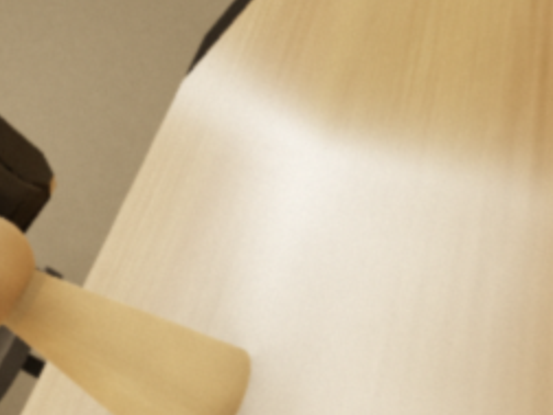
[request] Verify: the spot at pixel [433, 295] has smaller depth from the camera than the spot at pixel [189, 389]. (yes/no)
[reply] Yes.
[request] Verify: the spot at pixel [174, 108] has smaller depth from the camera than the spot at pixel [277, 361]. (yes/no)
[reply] No.
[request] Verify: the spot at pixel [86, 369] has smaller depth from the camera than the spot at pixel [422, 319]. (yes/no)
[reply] No.
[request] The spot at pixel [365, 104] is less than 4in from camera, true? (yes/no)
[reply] No.
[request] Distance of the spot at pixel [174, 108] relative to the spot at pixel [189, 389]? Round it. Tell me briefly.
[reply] Best guess: 11in.
